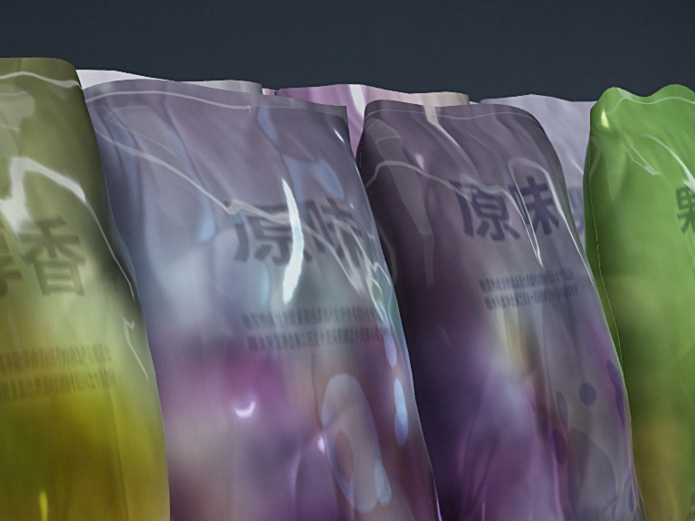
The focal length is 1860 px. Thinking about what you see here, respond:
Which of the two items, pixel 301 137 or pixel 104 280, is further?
pixel 301 137

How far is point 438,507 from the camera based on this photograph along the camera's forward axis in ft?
2.272

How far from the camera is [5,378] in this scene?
508mm

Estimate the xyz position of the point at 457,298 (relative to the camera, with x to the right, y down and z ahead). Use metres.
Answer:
(0.043, 0.015, 0.733)

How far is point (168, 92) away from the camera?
64.3 centimetres

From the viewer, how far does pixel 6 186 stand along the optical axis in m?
0.533

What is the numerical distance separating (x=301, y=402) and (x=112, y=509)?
0.112 meters

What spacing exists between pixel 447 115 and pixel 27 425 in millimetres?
326

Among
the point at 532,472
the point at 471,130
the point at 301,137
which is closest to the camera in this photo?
the point at 301,137

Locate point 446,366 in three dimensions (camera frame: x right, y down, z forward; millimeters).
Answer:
(38, 41, 722)

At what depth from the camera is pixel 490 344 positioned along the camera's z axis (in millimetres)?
739

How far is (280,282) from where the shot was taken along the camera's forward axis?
2.062 ft

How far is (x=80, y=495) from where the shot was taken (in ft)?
1.715

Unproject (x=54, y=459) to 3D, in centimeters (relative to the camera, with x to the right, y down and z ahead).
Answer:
(-8.1, 5.5, 51.7)

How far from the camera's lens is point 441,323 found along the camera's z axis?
72.5 centimetres

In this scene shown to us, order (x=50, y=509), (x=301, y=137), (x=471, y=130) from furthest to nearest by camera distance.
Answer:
(x=471, y=130), (x=301, y=137), (x=50, y=509)

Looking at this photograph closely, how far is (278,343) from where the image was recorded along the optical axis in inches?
24.45

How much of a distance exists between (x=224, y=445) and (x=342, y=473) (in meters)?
0.056

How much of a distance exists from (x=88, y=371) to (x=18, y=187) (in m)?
0.057

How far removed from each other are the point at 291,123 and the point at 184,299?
0.392 ft

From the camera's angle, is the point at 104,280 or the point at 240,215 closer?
the point at 104,280

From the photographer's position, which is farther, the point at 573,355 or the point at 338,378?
the point at 573,355

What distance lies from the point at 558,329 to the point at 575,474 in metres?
0.061
